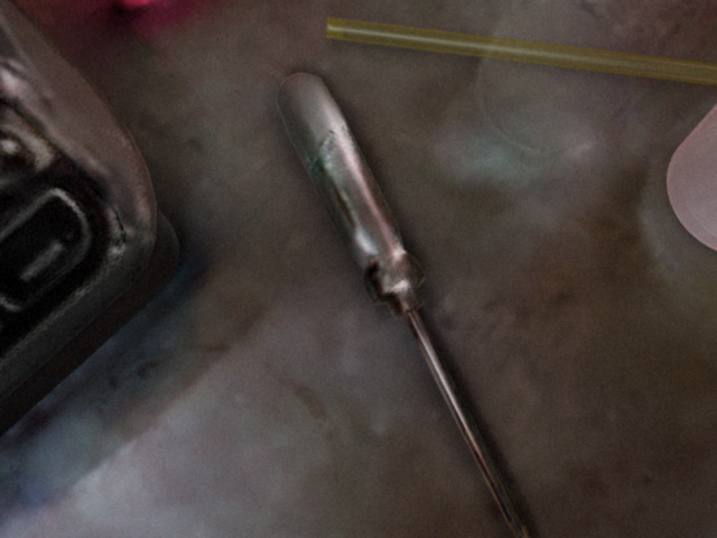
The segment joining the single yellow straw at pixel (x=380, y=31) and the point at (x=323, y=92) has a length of 5 centimeters.
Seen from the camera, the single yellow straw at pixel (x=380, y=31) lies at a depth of 29 centimeters.
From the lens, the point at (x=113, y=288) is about 19 centimeters away.
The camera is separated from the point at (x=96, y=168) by 17 centimeters.
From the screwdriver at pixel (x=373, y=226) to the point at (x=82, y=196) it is 11 centimeters.
